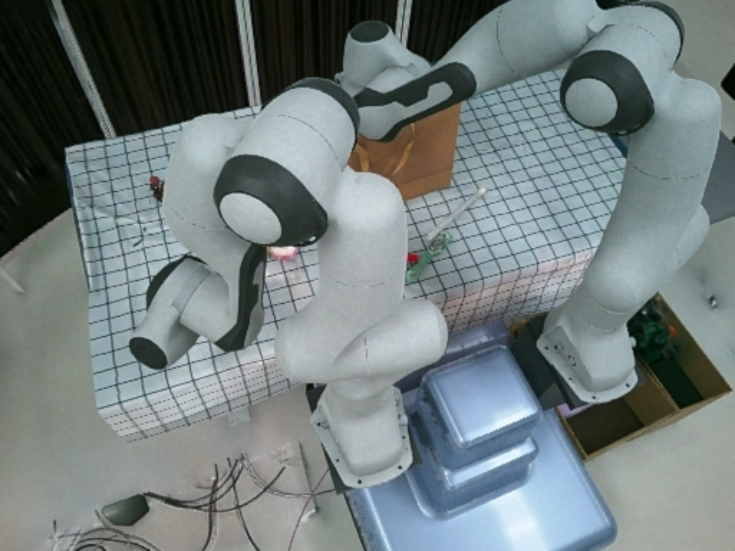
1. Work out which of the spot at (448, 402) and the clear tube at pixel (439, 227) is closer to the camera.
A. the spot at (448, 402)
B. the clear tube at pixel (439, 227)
A
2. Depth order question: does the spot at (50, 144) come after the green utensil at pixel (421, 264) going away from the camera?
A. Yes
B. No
A
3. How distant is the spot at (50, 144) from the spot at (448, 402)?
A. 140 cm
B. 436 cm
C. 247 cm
A
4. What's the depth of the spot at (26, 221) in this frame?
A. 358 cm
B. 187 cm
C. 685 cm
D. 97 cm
B
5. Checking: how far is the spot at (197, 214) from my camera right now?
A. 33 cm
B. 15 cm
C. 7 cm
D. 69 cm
D
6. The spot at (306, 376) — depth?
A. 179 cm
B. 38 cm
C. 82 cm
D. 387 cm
C
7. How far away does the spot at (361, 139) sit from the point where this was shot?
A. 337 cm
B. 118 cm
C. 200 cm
B
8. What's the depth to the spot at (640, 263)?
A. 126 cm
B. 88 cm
B
